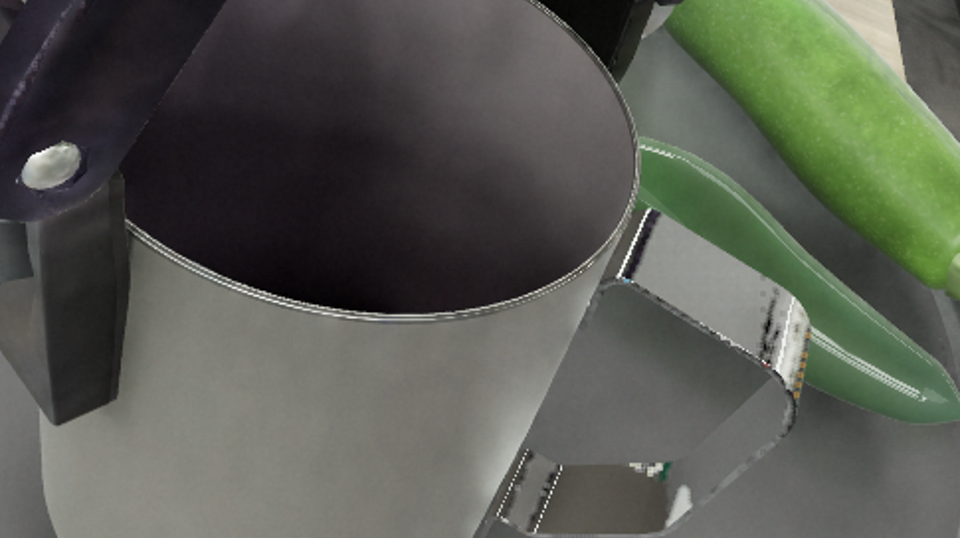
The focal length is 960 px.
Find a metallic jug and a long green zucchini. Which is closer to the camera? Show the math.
Metallic jug: at (440, 218), depth ≈ 17.2 cm
Long green zucchini: at (869, 161), depth ≈ 26.5 cm
Comparison: 17.2 < 26.5
Answer: metallic jug
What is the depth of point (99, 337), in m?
0.095
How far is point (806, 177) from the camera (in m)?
0.282
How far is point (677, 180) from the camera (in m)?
0.234
